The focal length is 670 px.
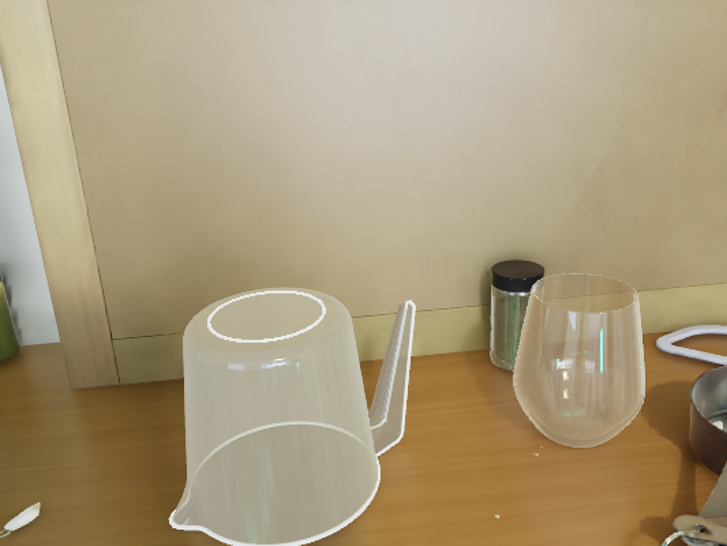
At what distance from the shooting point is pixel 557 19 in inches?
20.95

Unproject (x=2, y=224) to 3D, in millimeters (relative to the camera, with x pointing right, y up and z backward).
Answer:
(-348, 47, -647)

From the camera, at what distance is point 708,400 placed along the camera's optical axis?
47.9 centimetres

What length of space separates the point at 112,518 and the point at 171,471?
2.03 inches

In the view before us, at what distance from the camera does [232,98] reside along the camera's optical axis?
1.732ft

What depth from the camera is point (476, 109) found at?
1.796 ft

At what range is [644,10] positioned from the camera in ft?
1.76

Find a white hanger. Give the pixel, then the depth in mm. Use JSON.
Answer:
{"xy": [664, 344], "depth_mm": 590}

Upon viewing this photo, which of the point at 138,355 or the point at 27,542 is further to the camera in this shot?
the point at 138,355

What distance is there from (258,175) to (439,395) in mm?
232

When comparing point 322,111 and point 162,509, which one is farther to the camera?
point 322,111

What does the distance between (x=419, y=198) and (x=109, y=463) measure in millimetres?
316

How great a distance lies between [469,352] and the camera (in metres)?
0.61

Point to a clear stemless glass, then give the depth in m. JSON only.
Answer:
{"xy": [603, 376], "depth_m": 0.429}

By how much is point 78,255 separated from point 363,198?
239mm

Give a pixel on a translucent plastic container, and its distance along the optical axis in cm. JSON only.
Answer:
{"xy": [296, 400], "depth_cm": 37.8}

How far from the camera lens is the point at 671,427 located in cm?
48.7

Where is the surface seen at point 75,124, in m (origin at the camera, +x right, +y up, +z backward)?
(-0.224, 0.115, -0.523)

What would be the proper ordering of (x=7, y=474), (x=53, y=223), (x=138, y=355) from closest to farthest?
(x=7, y=474), (x=53, y=223), (x=138, y=355)

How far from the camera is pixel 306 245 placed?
0.57m
